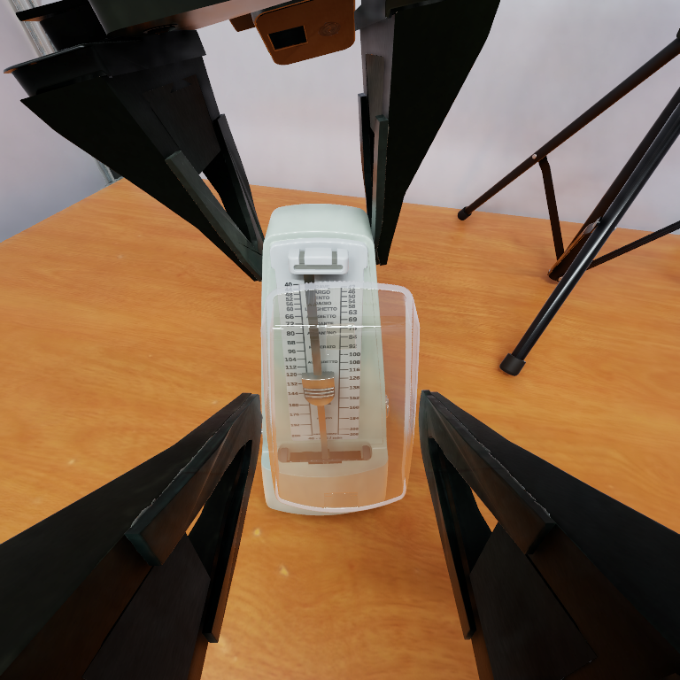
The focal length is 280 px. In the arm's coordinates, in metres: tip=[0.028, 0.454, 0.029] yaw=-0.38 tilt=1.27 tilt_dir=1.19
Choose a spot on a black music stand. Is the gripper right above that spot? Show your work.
Black music stand: pixel (577, 260)
Going straight down, the gripper lands at: (335, 491)
Error right in the picture ≈ 0.220 m
Error up in the picture ≈ 0.177 m
Picture right, in the arm's axes = (cos(yaw), sin(yaw)) = (cos(-0.38), sin(-0.38)) = (0.929, -0.371)
Picture up, in the arm's axes = (-sin(yaw), cos(yaw)) = (0.371, 0.929)
Move = error right × picture right + error up × picture up = 0.220 × (0.929, -0.371) + 0.177 × (0.371, 0.929) = (0.270, 0.083) m
Goal = tip + move = (0.028, 0.454) + (0.270, 0.083) = (0.298, 0.537) m
Distance to move = √(0.270² + 0.083²) = 0.282 m
Lined up (within 0.02 m)? 0.282 ≥ 0.02, so no
